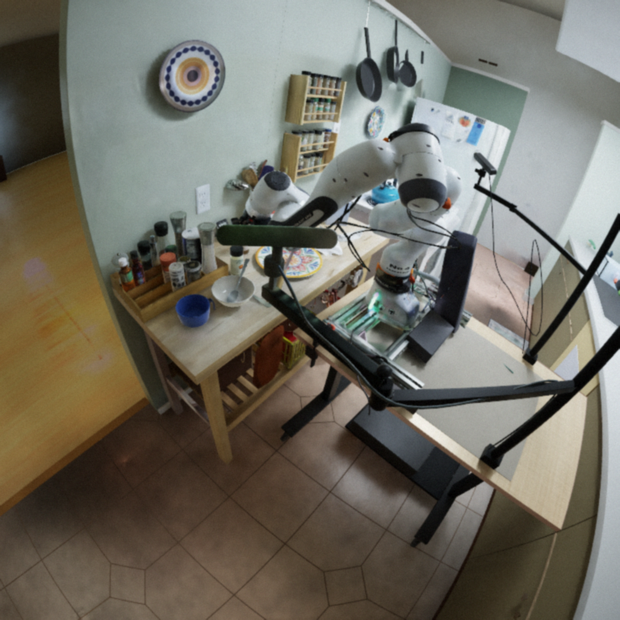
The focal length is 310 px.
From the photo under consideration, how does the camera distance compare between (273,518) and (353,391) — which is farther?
(353,391)

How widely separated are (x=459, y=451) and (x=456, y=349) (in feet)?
1.344

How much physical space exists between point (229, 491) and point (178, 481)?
10.61 inches

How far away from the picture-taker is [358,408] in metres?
1.827

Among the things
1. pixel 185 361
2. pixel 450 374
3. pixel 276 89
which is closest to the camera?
pixel 185 361

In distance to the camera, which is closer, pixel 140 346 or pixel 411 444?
pixel 140 346

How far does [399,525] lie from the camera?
1.300 m

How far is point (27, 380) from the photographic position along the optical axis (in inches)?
59.21

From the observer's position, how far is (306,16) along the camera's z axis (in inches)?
36.69

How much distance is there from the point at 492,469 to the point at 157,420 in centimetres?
164.6

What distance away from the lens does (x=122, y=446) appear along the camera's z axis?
1.394 m

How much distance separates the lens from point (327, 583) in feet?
3.457

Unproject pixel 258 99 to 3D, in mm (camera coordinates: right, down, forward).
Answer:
(-210, -860, 1067)

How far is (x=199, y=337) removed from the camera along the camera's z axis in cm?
88.5

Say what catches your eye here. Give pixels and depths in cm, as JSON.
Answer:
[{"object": "blue bowl", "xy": [188, 315], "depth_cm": 93.9}, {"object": "wooden spice shelf", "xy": [295, 106], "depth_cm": 117.6}, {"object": "reddish-brown oval slab", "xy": [275, 337], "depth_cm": 101.1}, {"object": "dark l-shaped block", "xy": [450, 281], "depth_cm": 102.4}]

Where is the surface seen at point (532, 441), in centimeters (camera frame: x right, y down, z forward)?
(72.4, 42.7, 77.4)

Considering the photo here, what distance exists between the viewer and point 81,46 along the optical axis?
1.492 feet

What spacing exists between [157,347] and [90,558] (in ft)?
3.815
